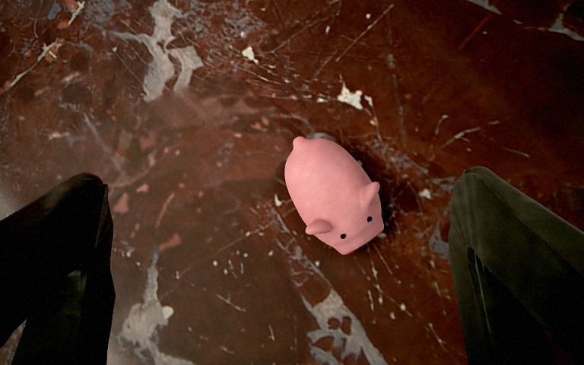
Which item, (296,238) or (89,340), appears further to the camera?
(296,238)

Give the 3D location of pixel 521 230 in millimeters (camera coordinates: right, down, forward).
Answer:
(29, 6, 65)

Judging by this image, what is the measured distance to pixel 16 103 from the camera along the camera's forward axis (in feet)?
0.78

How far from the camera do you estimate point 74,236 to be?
0.07 metres

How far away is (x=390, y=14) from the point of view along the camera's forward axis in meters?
0.22

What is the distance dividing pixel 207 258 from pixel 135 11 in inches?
4.70

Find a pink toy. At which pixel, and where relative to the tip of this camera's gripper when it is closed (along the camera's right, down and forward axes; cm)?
(338,207), offset (1.9, 0.5, 9.7)

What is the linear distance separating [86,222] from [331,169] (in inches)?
4.84

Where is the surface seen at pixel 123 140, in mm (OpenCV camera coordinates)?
(-75, -19, 229)

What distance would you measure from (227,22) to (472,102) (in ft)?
0.37

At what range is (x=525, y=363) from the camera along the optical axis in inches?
2.98

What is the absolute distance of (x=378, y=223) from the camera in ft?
0.65

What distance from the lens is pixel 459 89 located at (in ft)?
0.71

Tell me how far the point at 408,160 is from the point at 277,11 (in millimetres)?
89

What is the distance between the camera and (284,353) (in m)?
0.21

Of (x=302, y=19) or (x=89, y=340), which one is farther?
(x=302, y=19)

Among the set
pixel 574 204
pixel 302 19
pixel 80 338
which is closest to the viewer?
pixel 80 338

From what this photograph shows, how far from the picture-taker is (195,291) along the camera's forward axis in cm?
21.5
